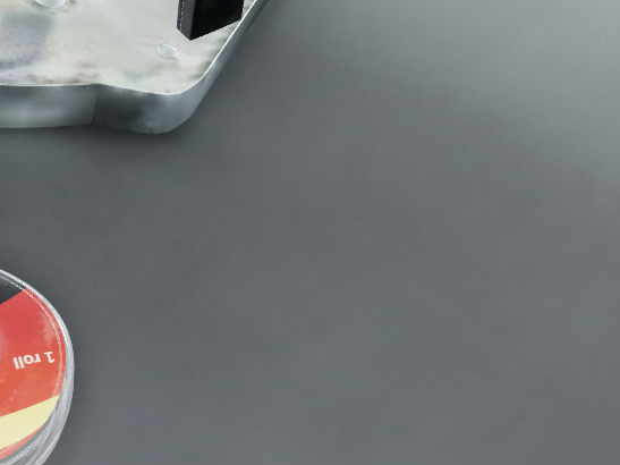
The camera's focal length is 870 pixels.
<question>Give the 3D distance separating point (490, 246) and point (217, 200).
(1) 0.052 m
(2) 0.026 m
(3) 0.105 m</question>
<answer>(3) 0.105 m</answer>
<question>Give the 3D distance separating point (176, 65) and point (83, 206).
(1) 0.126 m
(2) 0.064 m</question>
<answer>(2) 0.064 m</answer>
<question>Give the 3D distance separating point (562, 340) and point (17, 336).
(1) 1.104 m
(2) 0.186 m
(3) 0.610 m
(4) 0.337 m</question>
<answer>(2) 0.186 m</answer>
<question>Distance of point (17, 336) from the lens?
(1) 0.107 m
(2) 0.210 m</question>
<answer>(2) 0.210 m</answer>
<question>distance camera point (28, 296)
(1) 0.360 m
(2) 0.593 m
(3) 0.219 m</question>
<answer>(3) 0.219 m</answer>
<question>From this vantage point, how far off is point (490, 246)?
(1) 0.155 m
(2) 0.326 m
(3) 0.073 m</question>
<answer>(2) 0.326 m</answer>
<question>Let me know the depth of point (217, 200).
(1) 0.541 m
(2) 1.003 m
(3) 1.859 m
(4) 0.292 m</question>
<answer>(4) 0.292 m</answer>
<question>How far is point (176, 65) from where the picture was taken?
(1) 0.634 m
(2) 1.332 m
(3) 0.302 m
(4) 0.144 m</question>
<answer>(3) 0.302 m</answer>
